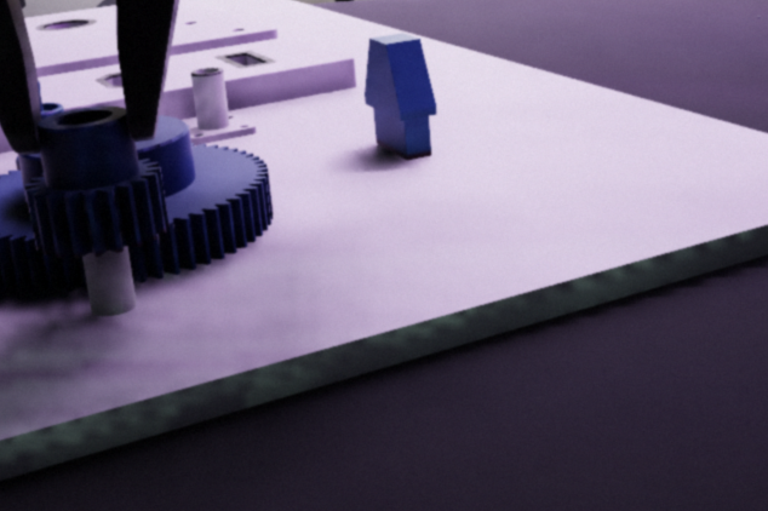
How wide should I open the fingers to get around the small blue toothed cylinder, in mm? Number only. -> 22
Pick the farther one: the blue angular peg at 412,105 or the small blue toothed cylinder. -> blue angular peg
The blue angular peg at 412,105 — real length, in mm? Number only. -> 29
